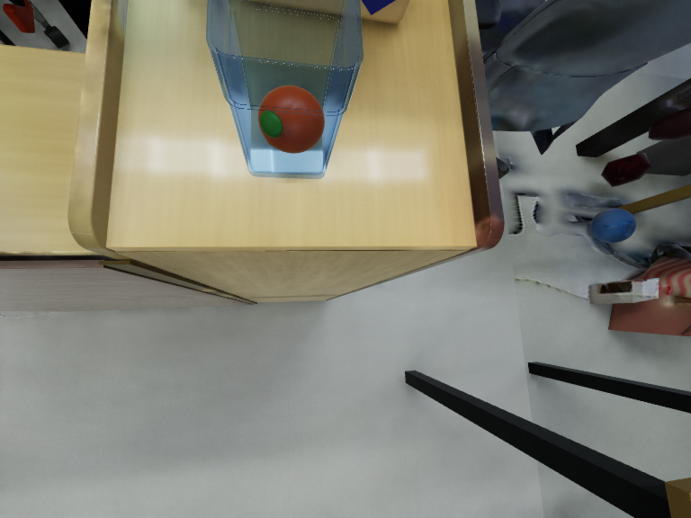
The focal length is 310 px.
camera range to the point at x=3, y=115: 21 cm
camera range to the point at x=321, y=313: 120 cm
camera range to the point at x=471, y=69: 25 cm
camera range to the point at x=507, y=280: 138 cm
camera range to the point at x=395, y=500: 114 cm
camera range to the point at x=476, y=511: 118 cm
the point at x=542, y=232 camera range: 146 cm
